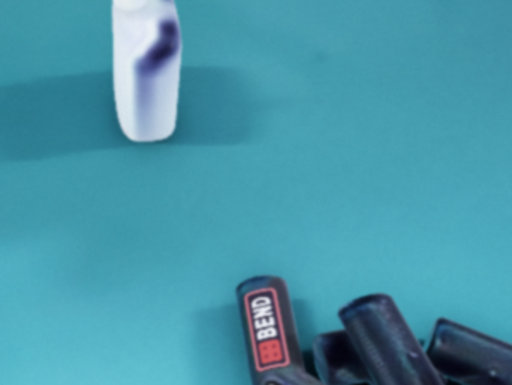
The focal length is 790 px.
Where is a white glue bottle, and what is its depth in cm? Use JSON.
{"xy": [139, 99], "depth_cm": 36.6}
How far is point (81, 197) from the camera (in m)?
0.38
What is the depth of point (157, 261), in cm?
35.9
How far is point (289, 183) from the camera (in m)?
0.38
